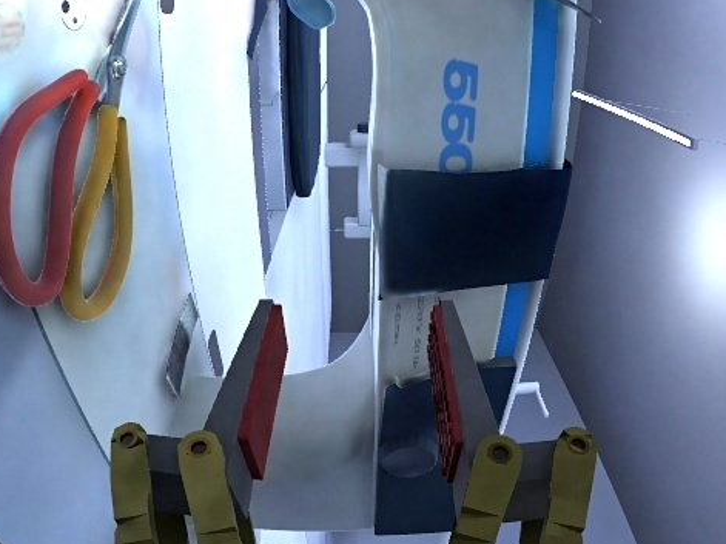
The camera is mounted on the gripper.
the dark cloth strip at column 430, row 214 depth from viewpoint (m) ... 0.180
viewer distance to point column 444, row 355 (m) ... 0.131
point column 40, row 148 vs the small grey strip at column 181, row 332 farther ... small grey strip at column 181, row 332
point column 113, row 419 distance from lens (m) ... 0.214
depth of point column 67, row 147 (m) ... 0.159
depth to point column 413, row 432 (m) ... 0.239
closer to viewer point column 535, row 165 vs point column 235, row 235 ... point column 535, row 165
